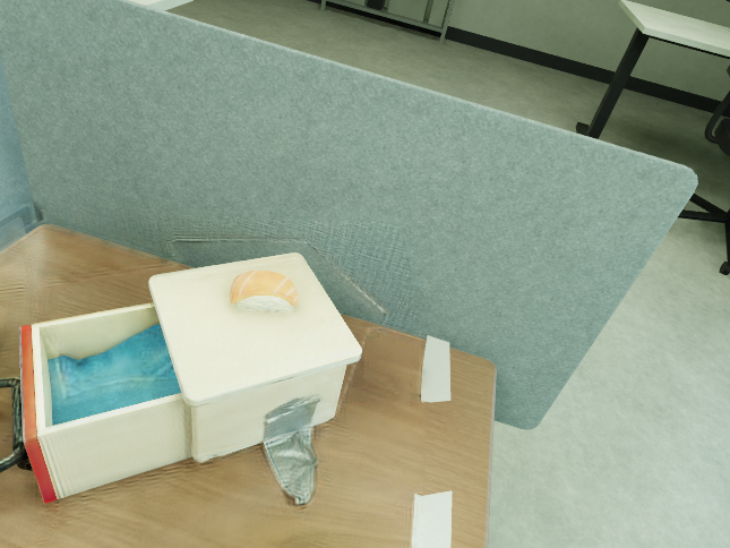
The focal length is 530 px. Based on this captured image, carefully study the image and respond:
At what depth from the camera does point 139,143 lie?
57.5cm

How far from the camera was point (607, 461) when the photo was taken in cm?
137.1

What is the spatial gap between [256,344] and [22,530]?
21.3 centimetres

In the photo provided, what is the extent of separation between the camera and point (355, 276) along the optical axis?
614 millimetres

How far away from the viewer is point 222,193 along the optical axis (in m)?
0.588

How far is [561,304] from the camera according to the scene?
569 millimetres

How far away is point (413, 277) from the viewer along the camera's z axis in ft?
1.952

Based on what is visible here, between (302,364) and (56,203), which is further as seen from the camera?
(56,203)

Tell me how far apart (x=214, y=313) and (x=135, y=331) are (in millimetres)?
82

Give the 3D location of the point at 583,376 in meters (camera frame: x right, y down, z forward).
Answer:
(0.659, 0.308, 1.594)

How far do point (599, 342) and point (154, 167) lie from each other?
1.558 meters

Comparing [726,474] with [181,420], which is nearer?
[181,420]

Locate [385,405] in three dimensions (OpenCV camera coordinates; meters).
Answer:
(0.021, 0.135, 0.543)

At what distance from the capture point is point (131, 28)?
501 millimetres

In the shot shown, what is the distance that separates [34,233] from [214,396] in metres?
0.399

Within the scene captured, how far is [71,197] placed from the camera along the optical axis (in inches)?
25.41

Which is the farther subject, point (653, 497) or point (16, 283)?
point (653, 497)
